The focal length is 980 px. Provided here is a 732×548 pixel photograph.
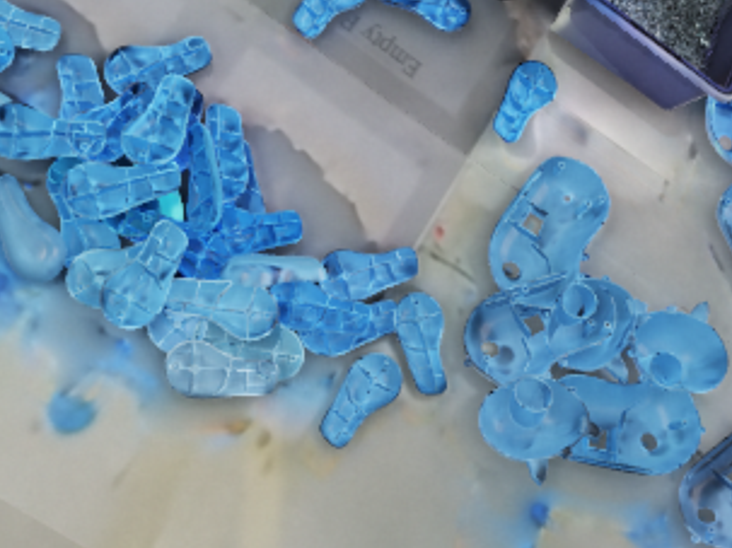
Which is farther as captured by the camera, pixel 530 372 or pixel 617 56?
pixel 617 56

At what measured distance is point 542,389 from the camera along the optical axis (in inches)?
26.69

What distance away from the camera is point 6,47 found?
0.665 meters

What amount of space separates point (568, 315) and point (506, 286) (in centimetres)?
5.1

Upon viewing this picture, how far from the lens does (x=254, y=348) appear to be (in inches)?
25.71

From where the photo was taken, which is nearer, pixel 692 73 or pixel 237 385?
pixel 237 385

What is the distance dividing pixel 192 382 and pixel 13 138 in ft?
0.613

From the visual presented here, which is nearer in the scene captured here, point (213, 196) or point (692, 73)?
point (213, 196)

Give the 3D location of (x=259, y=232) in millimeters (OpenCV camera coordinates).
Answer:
(-72, -27, 679)

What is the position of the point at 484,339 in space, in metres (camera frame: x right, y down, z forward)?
(0.086, 0.048, 0.707)

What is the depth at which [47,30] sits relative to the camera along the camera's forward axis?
67.3 centimetres

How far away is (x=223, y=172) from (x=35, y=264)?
0.137 meters

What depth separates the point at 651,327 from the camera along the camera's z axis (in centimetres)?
73.6

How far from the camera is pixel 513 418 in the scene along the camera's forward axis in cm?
67.9

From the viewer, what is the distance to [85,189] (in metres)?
0.637

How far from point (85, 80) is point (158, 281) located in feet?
0.502

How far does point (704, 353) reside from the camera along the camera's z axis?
736 mm
